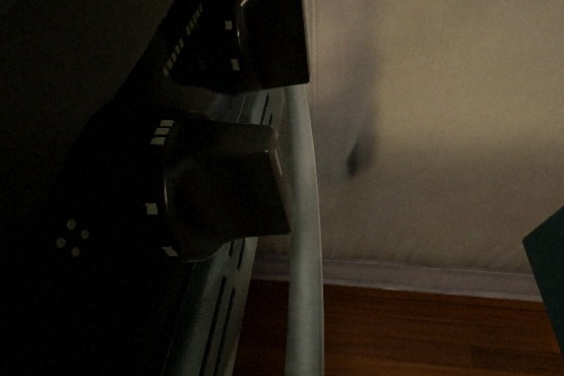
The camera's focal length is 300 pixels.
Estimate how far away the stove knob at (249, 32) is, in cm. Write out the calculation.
True span ≈ 4.4 cm
Opposite edges: (212, 36), (306, 28)
Apparent span = √((306 - 212)² + (36 - 28)²) = 94 px
Depth = focal length × true span / apparent span = 300 × 4.4 / 94 = 14.0 cm
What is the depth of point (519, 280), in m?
0.81
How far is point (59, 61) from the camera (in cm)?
4.8
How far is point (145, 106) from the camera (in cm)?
8.8
